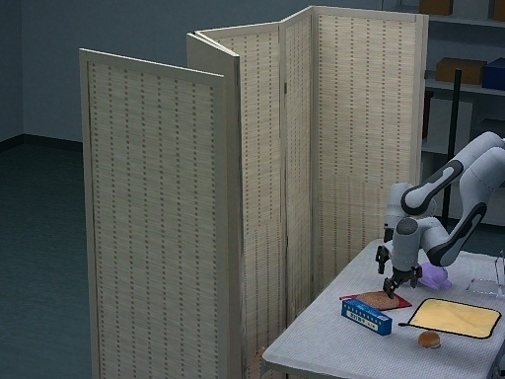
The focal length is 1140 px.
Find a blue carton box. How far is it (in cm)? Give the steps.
Pixel: (363, 315)
Edges: (361, 325), (370, 307)
Span in the image = √((370 - 361)² + (325 - 307)²) = 20 px
Physical span ≈ 7.3 cm
Distance = focal length × physical span / span in the image = 1140 × 7.3 / 20 = 416.1 cm
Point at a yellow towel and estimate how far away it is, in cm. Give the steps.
Pixel: (470, 319)
Edges: (415, 311), (496, 325)
Span in the image = √((496 - 415)² + (325 - 311)²) = 82 px
Physical span ≈ 28.8 cm
Distance = focal length × physical span / span in the image = 1140 × 28.8 / 82 = 400.4 cm
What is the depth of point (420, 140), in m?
4.767
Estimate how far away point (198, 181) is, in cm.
336.7
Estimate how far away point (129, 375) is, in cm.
373.1
